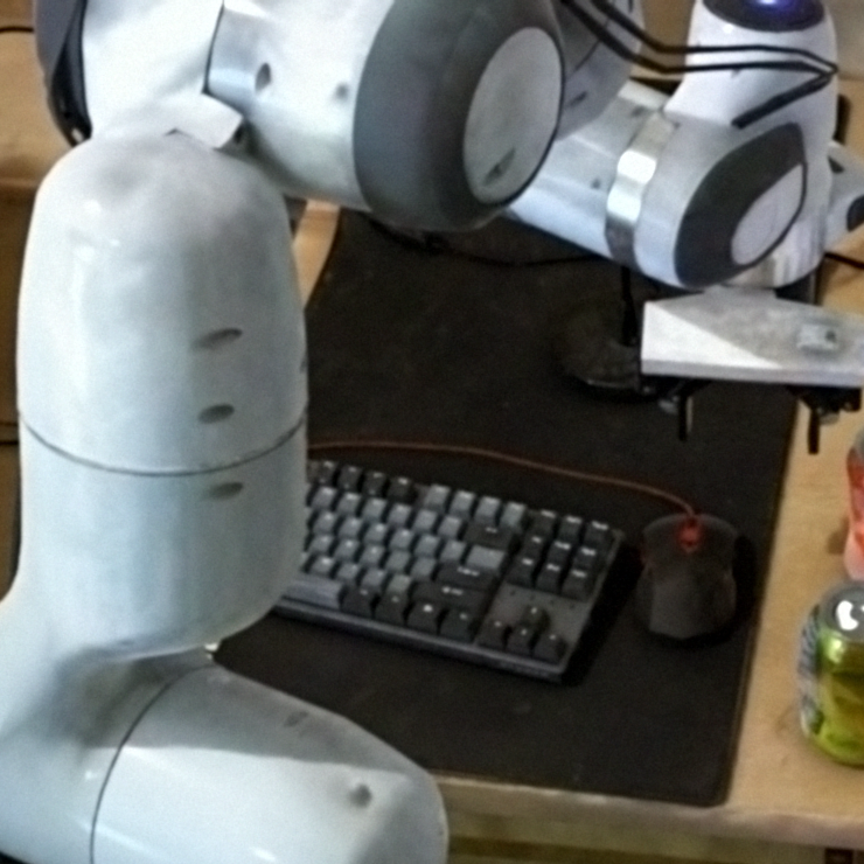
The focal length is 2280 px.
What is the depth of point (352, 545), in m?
1.577
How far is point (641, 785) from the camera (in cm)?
146.2
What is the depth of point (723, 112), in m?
1.221
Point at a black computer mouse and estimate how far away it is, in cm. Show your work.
Location: (685, 583)
Edge pixels: (639, 578), (735, 583)
Apparent span = √((735 − 639)² + (583 − 578)²) = 96 px
Real span ≈ 6.6 cm
Distance from the camera = focal length × real span / apparent span = 2280 × 6.6 / 96 = 156.8 cm
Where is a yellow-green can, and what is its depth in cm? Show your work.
Location: (861, 661)
Edge pixels: (855, 579), (855, 763)
Apparent span = 763 − 579 = 184 px
Real span ≈ 12.4 cm
Distance from the camera = focal length × real span / apparent span = 2280 × 12.4 / 184 = 153.7 cm
